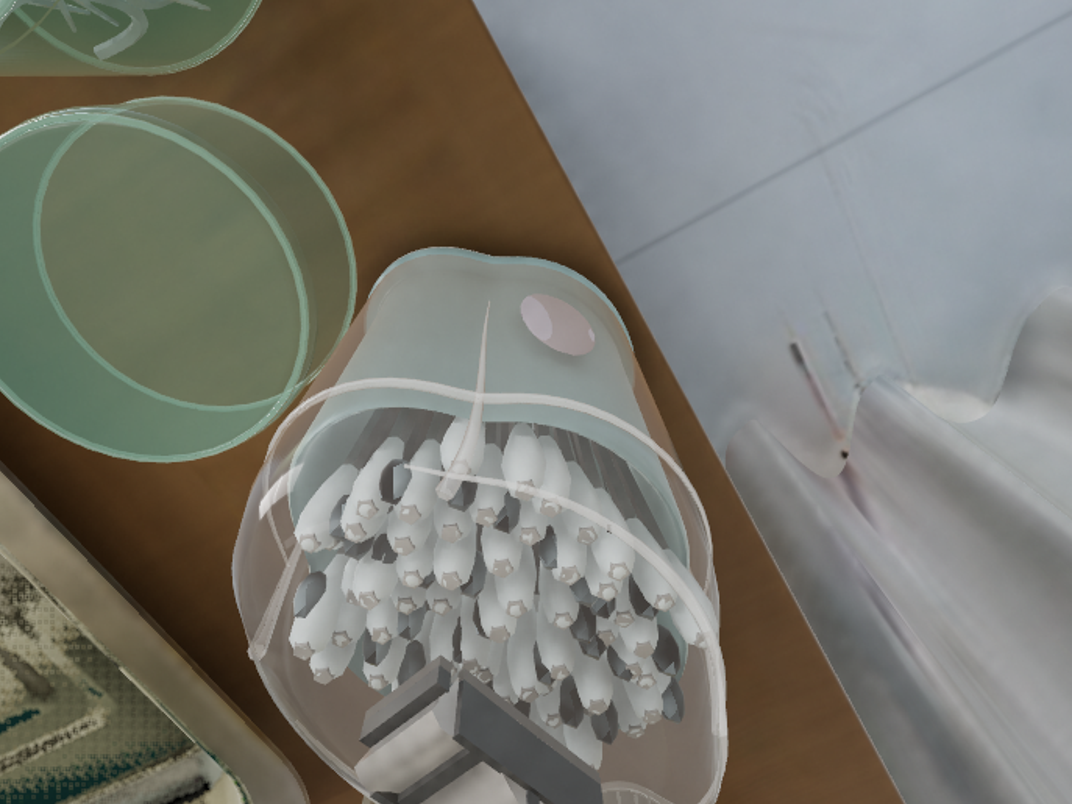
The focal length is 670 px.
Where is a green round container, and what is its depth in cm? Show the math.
Pixel: (183, 238)
Endpoints: (126, 101), (172, 461)
Apparent size = sqrt((172 - 126)^2 + (461 - 101)^2) = 363 px
Real size: about 5.9 cm
Depth = focal length * real size / apparent size = 670 * 5.9 / 363 = 10.9 cm
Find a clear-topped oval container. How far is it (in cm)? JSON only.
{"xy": [406, 498], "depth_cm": 5.8}
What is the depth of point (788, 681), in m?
0.179
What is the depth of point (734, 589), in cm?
16.7
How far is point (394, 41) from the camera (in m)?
0.121
